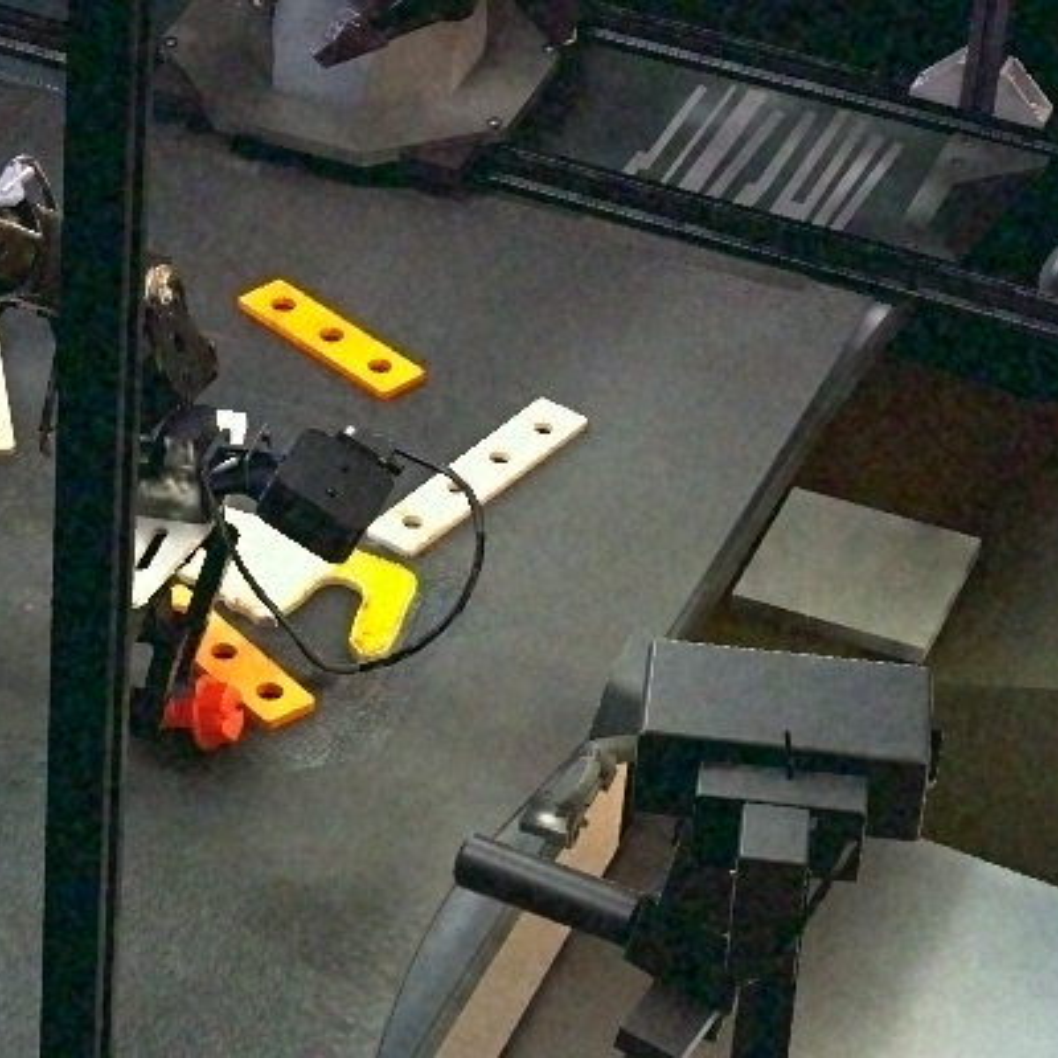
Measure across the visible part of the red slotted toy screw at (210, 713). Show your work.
Physical size ~ 3.4 cm
Edge pixels: (174, 698), (241, 727)
Size in the image = sqrt((241 - 174)**2 + (727 - 698)**2) = 73 px
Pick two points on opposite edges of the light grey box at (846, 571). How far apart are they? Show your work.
Physical size ~ 11.2 cm
Edge pixels: (759, 546), (954, 602)
Size in the image = sqrt((954 - 759)**2 + (602 - 546)**2) = 203 px
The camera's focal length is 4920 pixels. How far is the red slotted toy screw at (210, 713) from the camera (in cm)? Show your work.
Depth = focal length * physical size / size in the image = 4920 * 3.4 / 73 = 229.2 cm
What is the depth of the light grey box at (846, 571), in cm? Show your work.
Depth = focal length * physical size / size in the image = 4920 * 11.2 / 203 = 271.4 cm
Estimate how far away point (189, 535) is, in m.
2.172
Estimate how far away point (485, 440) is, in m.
2.460
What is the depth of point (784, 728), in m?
1.659
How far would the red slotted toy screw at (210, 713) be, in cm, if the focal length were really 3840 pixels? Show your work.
Depth = focal length * physical size / size in the image = 3840 * 3.4 / 73 = 178.8 cm
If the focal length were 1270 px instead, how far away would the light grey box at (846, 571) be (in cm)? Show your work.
Depth = focal length * physical size / size in the image = 1270 * 11.2 / 203 = 70.1 cm
